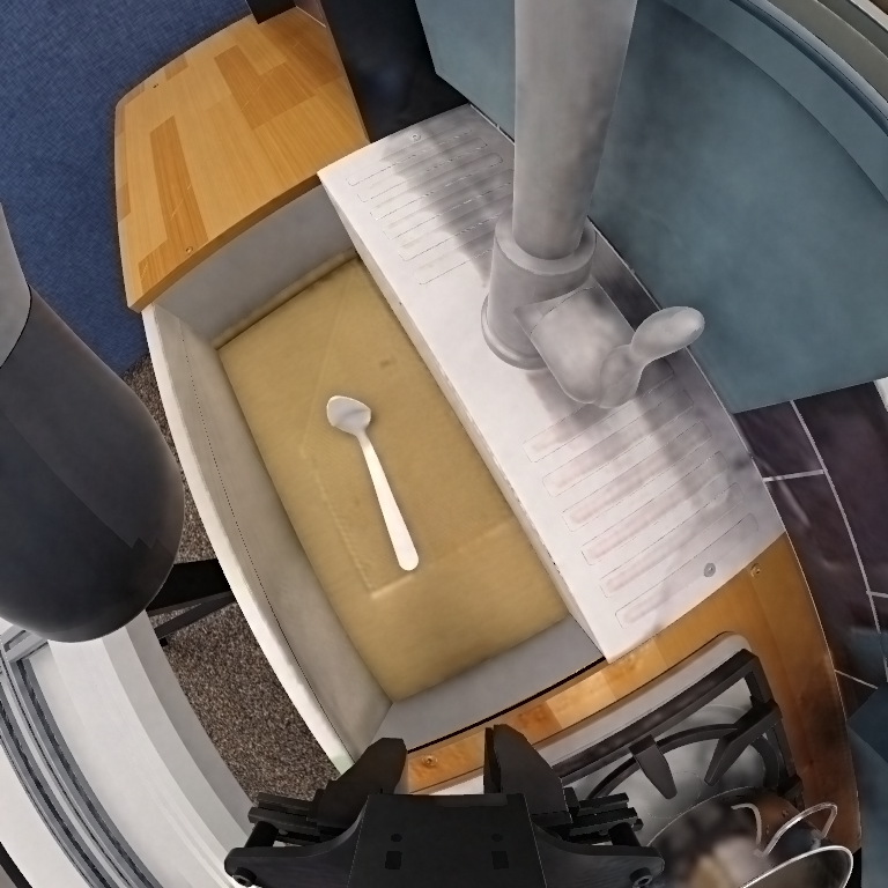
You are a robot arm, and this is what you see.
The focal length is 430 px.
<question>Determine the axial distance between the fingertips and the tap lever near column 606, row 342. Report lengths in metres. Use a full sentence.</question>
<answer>The forward offset of the tap lever near column 606, row 342 from the gripper's fingertips along the tool axis is 0.009 metres.</answer>
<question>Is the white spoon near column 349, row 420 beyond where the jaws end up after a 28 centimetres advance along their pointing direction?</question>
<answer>Nope</answer>
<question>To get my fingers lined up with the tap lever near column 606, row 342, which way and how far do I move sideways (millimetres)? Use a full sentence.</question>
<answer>With respect to the gripper tips, the lateral displacement of the tap lever near column 606, row 342 is 53 millimetres to the right.</answer>
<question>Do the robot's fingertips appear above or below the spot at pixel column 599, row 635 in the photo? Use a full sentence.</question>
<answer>The robot's fingertips appear below the spot at pixel column 599, row 635 in the photo.</answer>
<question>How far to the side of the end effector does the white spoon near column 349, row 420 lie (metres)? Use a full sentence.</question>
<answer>The sideways correction needed to align the end effector with the white spoon near column 349, row 420 is 0.068 metres to the left.</answer>
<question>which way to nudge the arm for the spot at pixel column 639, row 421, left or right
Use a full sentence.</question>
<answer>Relative to the end effector, the spot at pixel column 639, row 421 falls on the right.</answer>
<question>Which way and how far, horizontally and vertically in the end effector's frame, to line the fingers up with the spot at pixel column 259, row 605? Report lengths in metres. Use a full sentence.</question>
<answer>The sideways and vertical offset from the gripper's axis to the spot at pixel column 259, row 605 is 0.100 metres to the left and 0.018 metres up.</answer>
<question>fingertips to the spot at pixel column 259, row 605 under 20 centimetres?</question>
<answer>Yep</answer>
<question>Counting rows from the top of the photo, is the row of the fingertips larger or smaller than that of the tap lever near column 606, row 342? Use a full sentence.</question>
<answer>The row number is larger for the fingertips.</answer>
